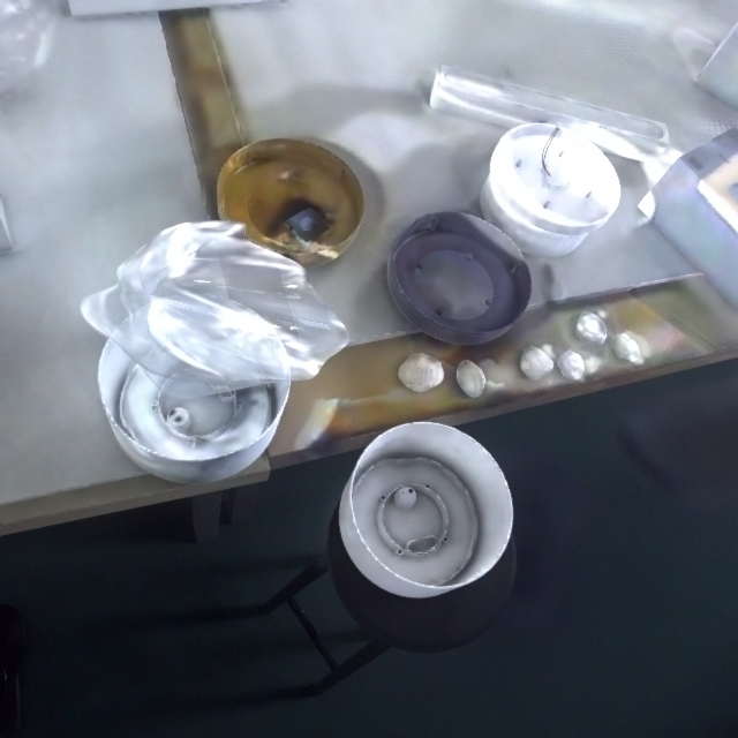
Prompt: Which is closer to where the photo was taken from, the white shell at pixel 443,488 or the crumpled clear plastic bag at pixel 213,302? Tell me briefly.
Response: The crumpled clear plastic bag is closest.

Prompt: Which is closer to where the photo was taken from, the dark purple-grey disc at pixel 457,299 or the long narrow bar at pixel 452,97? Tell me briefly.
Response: The dark purple-grey disc is closest.

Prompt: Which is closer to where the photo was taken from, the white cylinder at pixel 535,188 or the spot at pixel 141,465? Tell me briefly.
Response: The spot at pixel 141,465 is closest.

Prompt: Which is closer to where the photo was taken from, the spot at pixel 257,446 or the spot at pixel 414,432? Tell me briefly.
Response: The spot at pixel 257,446 is closest.

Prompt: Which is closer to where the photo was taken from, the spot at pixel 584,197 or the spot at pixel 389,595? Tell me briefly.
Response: The spot at pixel 389,595 is closest.

